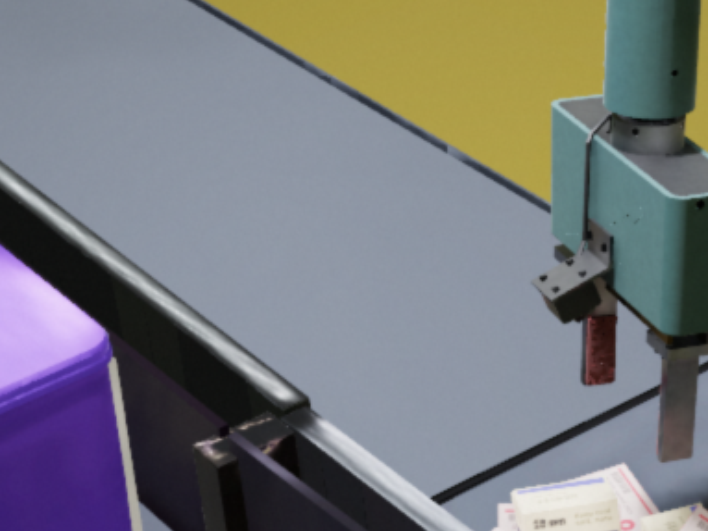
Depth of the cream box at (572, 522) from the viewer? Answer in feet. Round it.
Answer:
4
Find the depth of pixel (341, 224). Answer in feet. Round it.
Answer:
6
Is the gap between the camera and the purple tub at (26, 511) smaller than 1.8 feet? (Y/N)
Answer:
N
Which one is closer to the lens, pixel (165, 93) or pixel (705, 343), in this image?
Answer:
pixel (705, 343)
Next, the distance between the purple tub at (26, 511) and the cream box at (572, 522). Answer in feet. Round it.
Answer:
1
